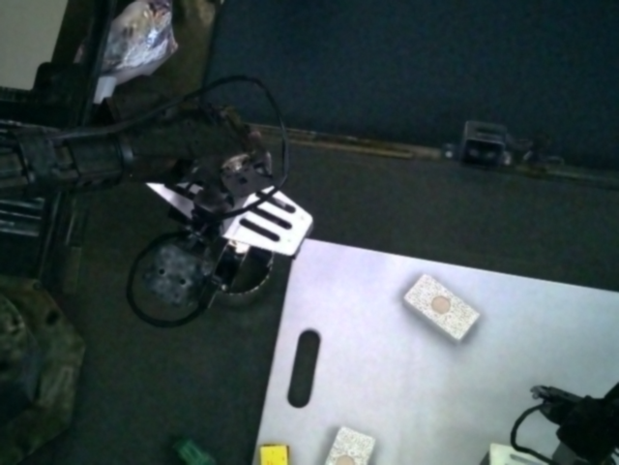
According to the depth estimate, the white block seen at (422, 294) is 1.38 m from the camera.
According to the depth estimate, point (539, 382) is 1.37 m from the camera.
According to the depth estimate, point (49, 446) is 1.31 m from the camera.
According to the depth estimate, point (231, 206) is 1.18 m from the camera.
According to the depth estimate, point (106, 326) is 1.38 m from the camera.
